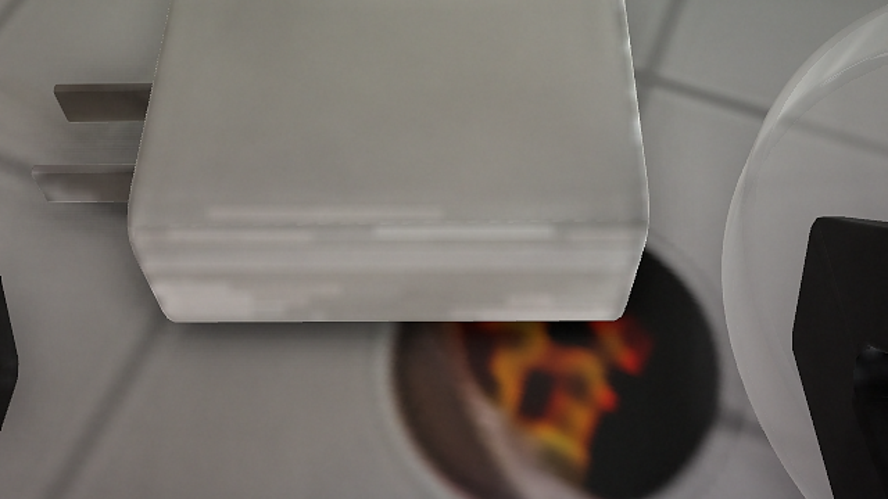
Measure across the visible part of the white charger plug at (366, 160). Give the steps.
Physical span ≈ 5.7 cm
Endpoints: (135, 160), (645, 160)
Span in pixels = 645 - 135 = 510 px
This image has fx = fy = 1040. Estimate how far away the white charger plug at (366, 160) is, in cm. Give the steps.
Depth = focal length × physical span / span in pixels = 1040 × 5.7 / 510 = 11.6 cm
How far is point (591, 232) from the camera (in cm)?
11.3
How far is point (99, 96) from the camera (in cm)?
13.4
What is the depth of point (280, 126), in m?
0.119
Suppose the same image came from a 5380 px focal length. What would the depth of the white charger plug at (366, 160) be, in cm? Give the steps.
Depth = focal length × physical span / span in pixels = 5380 × 5.7 / 510 = 60.1 cm
